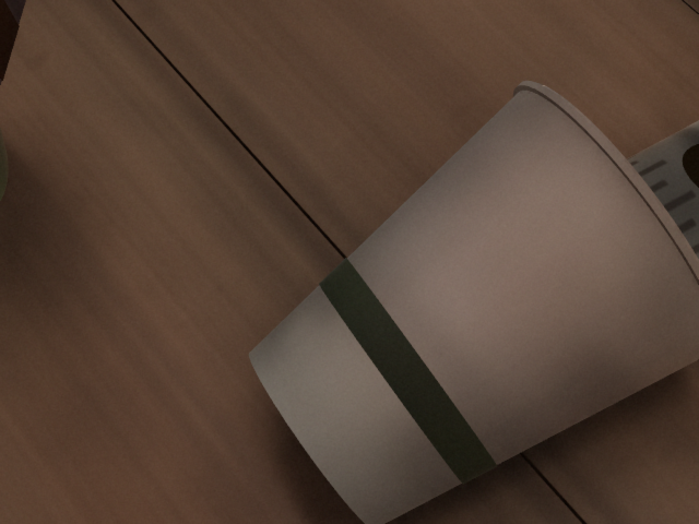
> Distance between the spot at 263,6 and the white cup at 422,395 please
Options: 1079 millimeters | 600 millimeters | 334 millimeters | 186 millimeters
186 millimeters
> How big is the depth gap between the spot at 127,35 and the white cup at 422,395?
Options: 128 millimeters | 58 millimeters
128 millimeters
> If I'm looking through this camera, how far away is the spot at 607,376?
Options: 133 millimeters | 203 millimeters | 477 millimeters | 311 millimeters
311 millimeters
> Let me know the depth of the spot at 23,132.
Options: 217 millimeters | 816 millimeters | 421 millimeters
421 millimeters
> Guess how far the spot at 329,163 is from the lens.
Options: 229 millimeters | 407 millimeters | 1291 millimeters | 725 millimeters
407 millimeters
